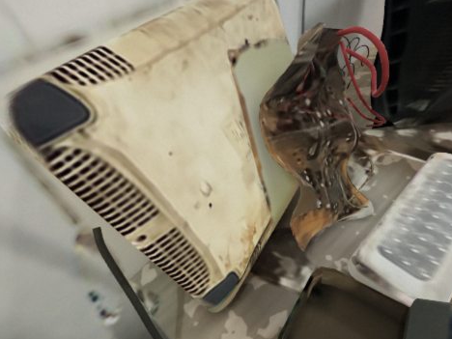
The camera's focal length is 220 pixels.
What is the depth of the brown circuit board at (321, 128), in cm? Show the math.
Actual size ≈ 26.0 cm
Edges: (314, 235), (328, 28)
Apparent size = √((328 − 314)² + (235 − 28)²) = 207 px
Depth = focal length × actual size ÷ apparent size = 220 × 26.0 ÷ 207 = 27.6 cm
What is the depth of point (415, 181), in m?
0.305
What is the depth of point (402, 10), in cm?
31.2
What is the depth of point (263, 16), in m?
0.278
